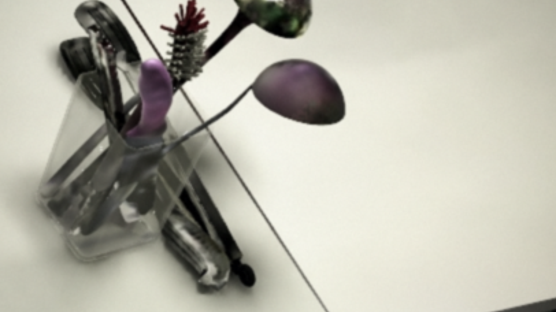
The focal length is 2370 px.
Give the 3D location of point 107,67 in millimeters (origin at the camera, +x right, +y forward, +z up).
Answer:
(-157, 2180, 81)

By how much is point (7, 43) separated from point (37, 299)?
1.149 ft

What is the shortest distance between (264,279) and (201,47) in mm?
259

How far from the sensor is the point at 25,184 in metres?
2.317

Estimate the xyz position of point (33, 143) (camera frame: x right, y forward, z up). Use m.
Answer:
(-0.244, 2.362, 0.013)

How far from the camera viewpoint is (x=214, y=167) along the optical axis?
242.9cm

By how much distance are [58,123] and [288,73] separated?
33.3cm

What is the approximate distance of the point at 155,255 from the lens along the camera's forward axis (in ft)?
7.580

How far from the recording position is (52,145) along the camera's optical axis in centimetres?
236.9

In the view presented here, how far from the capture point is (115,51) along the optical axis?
238.9 cm

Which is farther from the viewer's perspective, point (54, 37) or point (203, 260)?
point (54, 37)

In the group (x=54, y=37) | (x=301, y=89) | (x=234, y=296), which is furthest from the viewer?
(x=54, y=37)

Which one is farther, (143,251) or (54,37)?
(54,37)

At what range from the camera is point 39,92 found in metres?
2.418

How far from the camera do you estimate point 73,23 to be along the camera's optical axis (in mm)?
2511

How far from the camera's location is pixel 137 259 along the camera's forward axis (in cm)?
229.8

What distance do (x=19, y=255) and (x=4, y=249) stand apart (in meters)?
0.015
